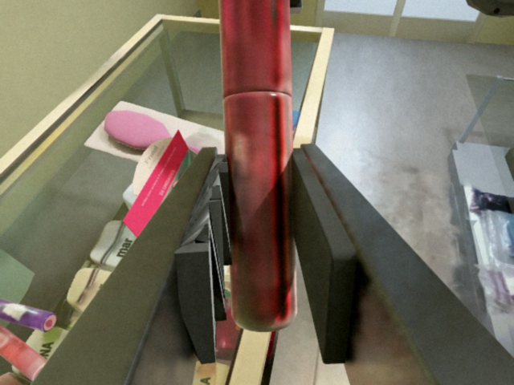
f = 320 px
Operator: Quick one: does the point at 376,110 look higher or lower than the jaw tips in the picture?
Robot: The point at 376,110 is higher in the picture.
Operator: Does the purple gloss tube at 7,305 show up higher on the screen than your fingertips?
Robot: No.
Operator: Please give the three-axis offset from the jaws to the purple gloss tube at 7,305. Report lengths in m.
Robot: I can touch the purple gloss tube at 7,305 with my fingertips by moving 0.234 m to the left, 0.187 m down and 0.161 m forward.
